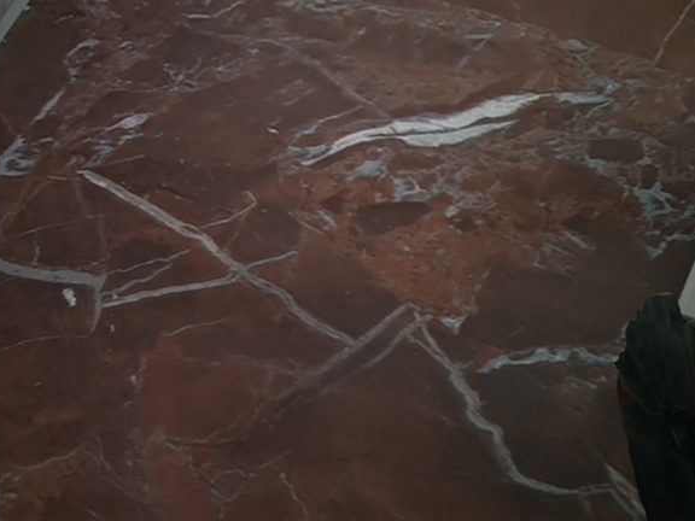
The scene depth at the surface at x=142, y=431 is 25.2 cm.
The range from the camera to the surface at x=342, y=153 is 31.6 cm.
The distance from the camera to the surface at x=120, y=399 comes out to 25.9 cm.
